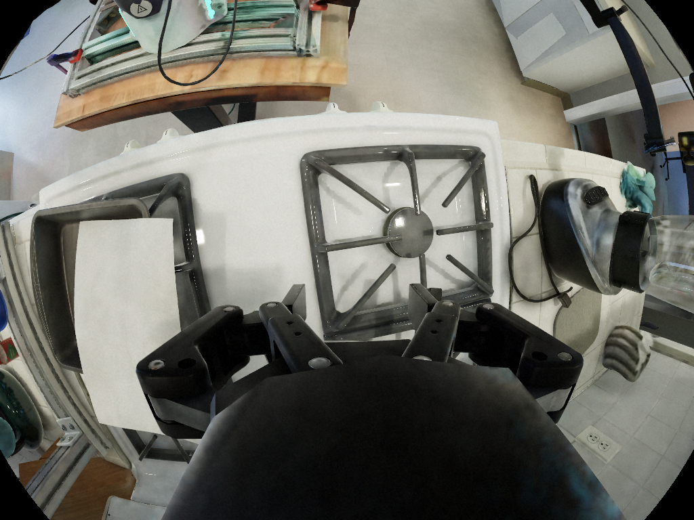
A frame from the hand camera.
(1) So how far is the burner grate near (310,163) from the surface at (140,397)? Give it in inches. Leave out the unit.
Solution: 14.1
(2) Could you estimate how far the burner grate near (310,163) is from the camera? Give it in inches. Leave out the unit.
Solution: 11.8
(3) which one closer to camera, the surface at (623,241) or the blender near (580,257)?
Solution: surface at (623,241)
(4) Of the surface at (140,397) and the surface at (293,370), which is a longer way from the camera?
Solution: surface at (140,397)
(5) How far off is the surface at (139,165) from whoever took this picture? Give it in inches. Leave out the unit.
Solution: 10.6
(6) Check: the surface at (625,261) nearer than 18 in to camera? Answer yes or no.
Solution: Yes
